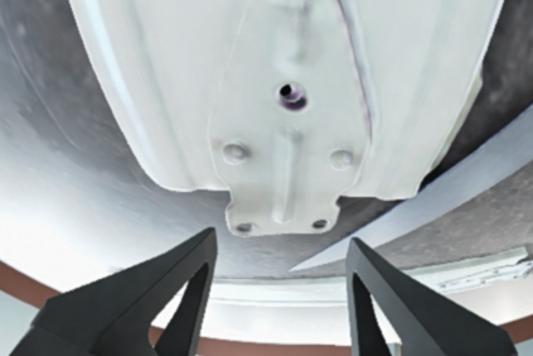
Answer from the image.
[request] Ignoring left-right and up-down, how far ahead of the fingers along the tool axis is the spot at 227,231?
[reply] Roughly 3.5cm ahead of the tips.
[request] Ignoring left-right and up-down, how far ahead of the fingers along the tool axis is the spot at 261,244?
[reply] Roughly 4.1cm ahead of the tips.
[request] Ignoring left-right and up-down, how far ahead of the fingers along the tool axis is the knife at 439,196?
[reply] Roughly 0.5cm ahead of the tips.
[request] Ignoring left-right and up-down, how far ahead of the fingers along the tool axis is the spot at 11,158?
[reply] Roughly 1.0cm ahead of the tips.
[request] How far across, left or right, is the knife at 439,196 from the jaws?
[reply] That's 6.7cm right.
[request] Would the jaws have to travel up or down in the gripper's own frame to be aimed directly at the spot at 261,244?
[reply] Move down.
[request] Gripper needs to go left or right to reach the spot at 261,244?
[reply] My answer: left.
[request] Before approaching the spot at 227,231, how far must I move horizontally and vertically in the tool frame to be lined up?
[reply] It's 3.4cm left and 2.2cm down.
